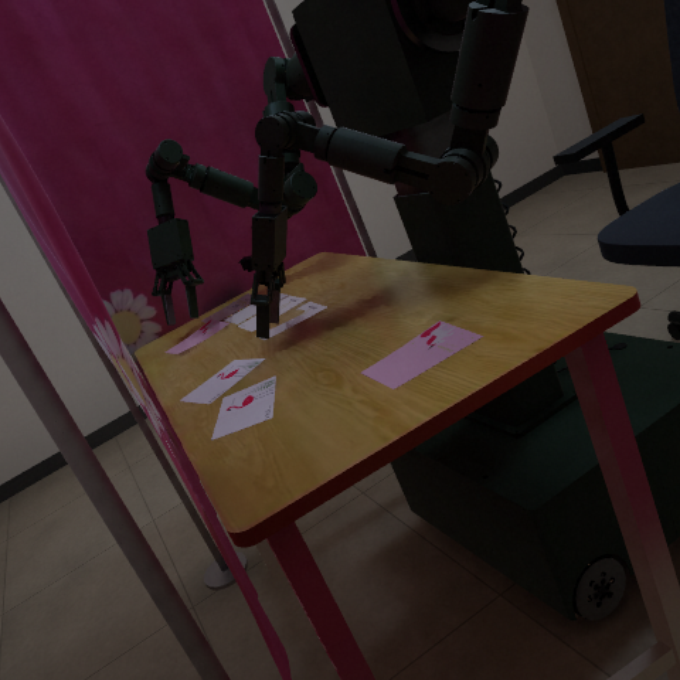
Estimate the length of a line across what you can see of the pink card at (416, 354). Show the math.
Real size ≈ 13.8 cm
Edge pixels: (375, 380), (461, 328)
Apparent size = √((461 - 375)² + (380 - 328)²) = 100 px
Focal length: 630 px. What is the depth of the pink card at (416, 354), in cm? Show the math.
Depth = focal length · real size / apparent size = 630 · 13.8 / 100 = 86.9 cm
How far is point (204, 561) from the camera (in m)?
1.960
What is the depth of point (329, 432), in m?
0.756
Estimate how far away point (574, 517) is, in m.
1.136
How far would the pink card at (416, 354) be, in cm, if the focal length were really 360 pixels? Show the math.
Depth = focal length · real size / apparent size = 360 · 13.8 / 100 = 49.7 cm
